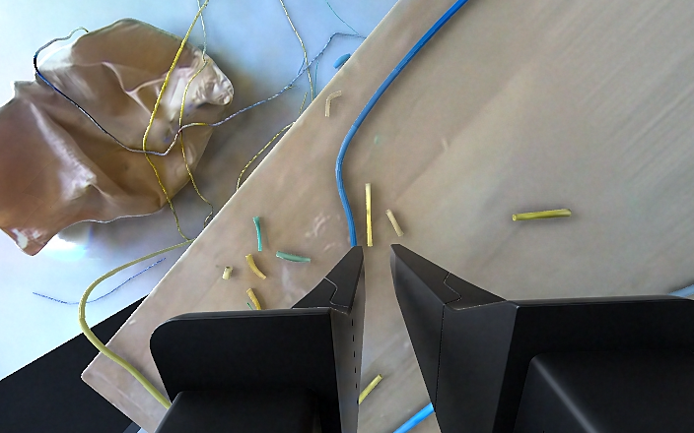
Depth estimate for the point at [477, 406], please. Approximately 5.1cm.
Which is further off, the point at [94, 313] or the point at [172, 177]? The farther one is the point at [94, 313].
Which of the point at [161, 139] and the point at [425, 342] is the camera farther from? I think the point at [161, 139].
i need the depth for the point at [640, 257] Close to 14.6cm.
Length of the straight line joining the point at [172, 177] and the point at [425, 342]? Somewhere around 66.6cm.
